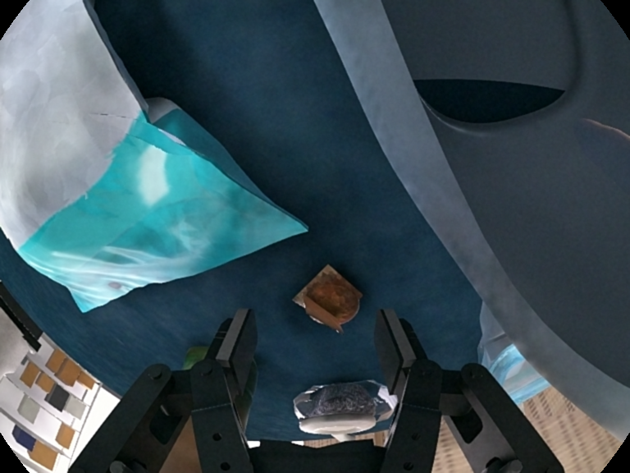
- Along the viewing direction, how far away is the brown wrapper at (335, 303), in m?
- 0.124 meters
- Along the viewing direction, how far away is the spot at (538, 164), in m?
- 0.071 meters
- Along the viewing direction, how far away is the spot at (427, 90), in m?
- 0.083 meters
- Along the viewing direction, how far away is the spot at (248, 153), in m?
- 0.099 meters
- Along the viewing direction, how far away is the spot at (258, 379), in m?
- 0.204 meters
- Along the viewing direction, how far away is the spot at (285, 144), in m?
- 0.097 meters
